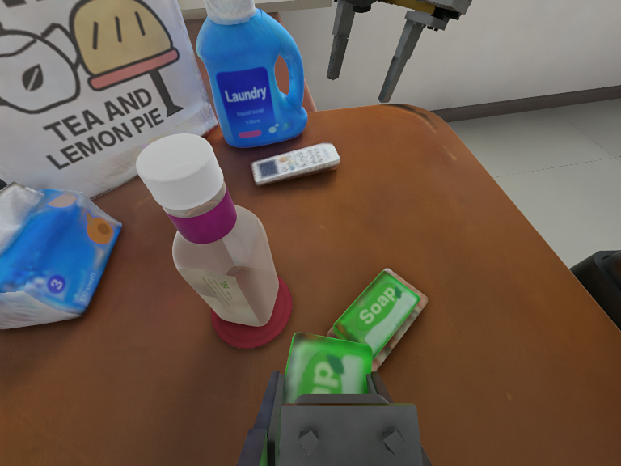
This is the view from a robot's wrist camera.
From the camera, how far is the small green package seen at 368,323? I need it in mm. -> roughly 254 mm
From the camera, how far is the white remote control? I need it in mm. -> roughly 413 mm
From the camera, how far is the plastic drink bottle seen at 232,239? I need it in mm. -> roughly 185 mm
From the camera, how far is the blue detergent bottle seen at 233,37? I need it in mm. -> roughly 340 mm
